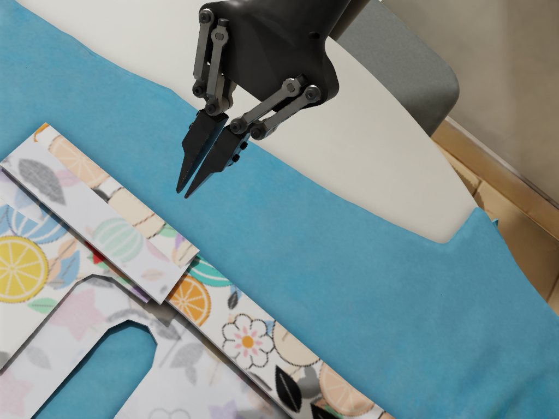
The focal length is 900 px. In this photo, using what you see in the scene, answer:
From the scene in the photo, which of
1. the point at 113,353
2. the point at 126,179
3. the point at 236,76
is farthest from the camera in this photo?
the point at 126,179

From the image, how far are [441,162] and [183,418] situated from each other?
13.74 inches

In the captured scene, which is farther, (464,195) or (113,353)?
(464,195)

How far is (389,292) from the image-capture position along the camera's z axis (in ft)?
2.483

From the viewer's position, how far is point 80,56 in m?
0.727

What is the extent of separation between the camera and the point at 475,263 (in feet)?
2.626

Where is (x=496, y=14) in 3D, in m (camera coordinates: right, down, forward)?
(0.370, -0.333, 1.537)

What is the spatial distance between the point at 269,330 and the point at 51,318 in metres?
0.164

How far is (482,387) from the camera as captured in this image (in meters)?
0.748

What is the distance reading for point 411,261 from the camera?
0.775 m

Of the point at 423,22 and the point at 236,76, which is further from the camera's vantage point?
the point at 423,22

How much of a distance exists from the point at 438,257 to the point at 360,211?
0.080 metres

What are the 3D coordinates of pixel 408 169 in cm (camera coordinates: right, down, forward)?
(11.8, -3.6, 82.1)

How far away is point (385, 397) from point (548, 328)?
0.182 metres

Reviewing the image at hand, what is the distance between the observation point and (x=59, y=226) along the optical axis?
66.4 cm

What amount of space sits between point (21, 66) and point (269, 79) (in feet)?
0.869

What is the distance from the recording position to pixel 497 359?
76.4 cm

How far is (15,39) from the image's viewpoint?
71.1 cm

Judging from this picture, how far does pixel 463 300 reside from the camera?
2.560 feet

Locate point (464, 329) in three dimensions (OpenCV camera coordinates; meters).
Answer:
(0.158, 0.102, 0.767)

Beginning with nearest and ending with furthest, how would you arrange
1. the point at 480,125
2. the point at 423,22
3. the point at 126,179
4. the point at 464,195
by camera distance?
the point at 126,179
the point at 464,195
the point at 423,22
the point at 480,125

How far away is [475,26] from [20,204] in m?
1.110

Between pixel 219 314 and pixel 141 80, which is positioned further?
pixel 141 80
